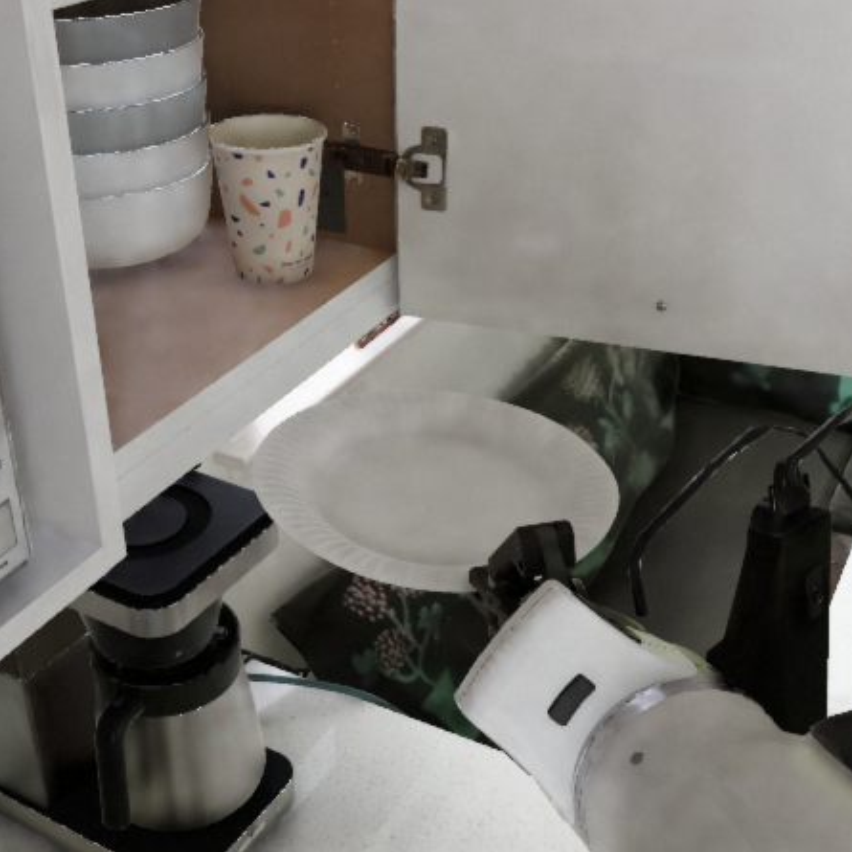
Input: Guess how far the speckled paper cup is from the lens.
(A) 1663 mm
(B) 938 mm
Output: B
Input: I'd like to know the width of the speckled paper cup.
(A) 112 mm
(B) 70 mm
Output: B
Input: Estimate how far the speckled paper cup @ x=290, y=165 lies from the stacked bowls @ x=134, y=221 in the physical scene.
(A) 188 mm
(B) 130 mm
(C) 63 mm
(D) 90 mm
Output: B
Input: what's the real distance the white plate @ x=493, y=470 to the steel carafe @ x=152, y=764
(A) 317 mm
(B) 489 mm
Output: B
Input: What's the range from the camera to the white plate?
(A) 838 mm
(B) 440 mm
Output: A
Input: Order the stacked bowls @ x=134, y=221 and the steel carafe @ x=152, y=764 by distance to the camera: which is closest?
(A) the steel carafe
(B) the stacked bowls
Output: B
